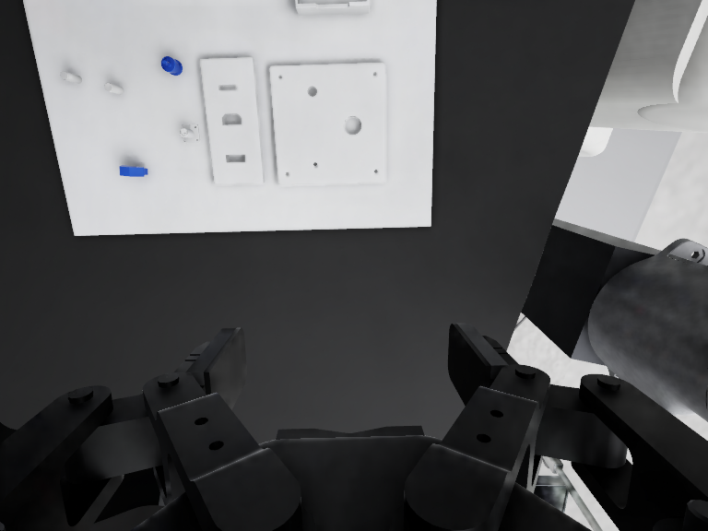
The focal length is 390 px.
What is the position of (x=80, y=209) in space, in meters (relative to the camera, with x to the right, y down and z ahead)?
(-0.290, -0.059, 0.415)

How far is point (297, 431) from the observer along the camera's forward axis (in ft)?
0.274

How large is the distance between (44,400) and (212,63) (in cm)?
45.1

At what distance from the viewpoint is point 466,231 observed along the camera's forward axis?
42.5cm

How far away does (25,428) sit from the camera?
82 millimetres

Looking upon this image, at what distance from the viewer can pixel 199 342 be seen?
0.462m

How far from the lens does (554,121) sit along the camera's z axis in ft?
1.294

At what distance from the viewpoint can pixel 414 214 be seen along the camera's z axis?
413mm

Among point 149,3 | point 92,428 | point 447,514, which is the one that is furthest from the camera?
point 149,3

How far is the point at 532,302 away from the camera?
57.9 centimetres

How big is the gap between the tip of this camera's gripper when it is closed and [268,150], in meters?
0.300

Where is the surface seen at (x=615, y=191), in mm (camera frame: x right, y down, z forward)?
(675, -192, 1010)

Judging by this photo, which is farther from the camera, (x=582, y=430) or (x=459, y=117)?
(x=459, y=117)

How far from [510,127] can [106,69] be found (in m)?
0.402

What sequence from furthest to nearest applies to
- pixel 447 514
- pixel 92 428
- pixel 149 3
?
pixel 149 3 > pixel 92 428 > pixel 447 514

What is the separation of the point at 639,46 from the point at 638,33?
0.049ft

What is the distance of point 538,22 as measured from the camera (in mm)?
372

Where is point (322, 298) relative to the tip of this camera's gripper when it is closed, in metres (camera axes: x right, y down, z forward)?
(-0.034, 0.006, 0.296)

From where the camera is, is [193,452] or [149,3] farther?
[149,3]

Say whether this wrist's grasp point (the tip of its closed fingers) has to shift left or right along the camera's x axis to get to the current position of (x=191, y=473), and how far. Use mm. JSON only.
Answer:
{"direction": "left", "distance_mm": 23}

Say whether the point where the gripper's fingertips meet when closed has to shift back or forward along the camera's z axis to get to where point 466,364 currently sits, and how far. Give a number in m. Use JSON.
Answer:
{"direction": "back", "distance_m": 0.023}

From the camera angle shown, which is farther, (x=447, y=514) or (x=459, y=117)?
(x=459, y=117)

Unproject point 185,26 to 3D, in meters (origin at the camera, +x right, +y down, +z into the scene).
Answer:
(-0.159, -0.225, 0.369)

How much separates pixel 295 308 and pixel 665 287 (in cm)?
38.2

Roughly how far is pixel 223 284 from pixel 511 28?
0.393 meters

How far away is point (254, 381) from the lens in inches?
18.70

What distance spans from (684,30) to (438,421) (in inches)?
19.33
